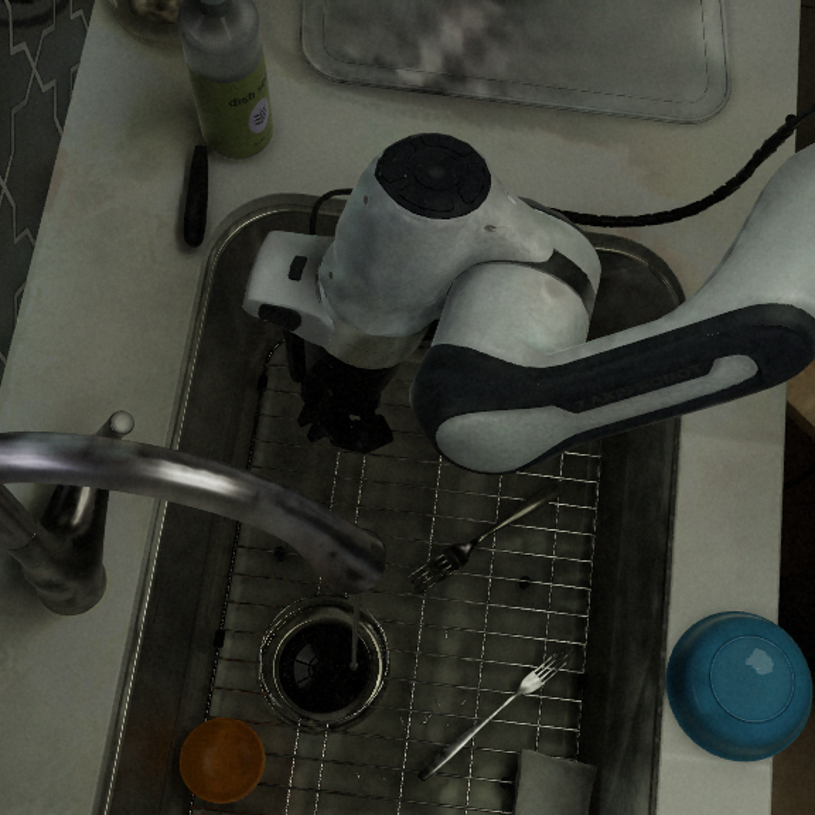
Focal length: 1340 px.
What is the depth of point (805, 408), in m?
1.361
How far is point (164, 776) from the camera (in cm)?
119.6
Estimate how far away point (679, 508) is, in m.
1.106
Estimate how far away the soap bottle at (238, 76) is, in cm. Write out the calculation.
Real size ~ 6.2 cm
Edges: (191, 83), (267, 72)
Size in the image = sqrt((267 - 191)**2 + (83 - 72)**2) = 77 px
Distance from the camera = focal length * real size / size in the image = 1340 * 6.2 / 77 = 107.9 cm
